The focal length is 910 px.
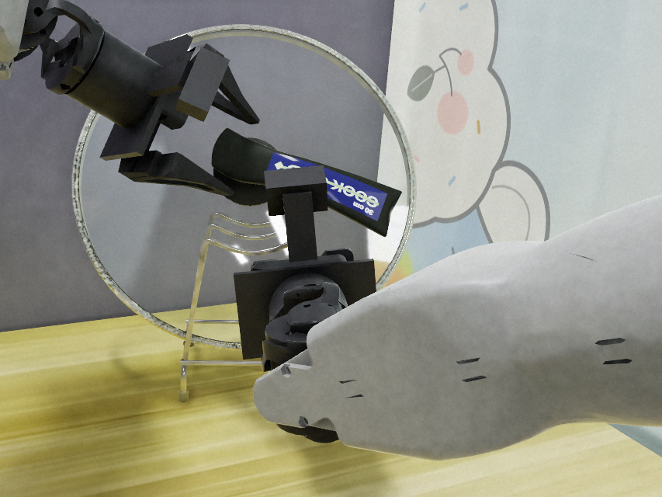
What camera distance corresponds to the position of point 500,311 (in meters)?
0.41

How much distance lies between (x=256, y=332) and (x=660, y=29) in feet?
1.26

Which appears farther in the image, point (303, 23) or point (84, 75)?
point (303, 23)

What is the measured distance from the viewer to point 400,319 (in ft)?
1.44

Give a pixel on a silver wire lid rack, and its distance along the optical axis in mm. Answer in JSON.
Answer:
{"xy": [184, 397], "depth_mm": 756}

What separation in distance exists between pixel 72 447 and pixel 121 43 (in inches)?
11.98

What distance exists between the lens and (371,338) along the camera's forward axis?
0.46 m

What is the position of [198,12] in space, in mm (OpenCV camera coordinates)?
(-130, -231, 893)

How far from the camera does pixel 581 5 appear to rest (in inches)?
30.25

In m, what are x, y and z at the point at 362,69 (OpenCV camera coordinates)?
(0.034, -0.193, 0.980)

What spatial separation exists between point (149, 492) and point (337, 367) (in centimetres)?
22.6

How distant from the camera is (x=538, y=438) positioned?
2.389 feet

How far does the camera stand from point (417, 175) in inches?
39.57

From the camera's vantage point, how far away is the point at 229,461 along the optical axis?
0.67 m

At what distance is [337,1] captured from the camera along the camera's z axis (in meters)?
0.95

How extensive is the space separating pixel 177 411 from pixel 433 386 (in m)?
0.36

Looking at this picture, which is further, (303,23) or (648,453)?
(303,23)

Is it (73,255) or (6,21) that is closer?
(6,21)
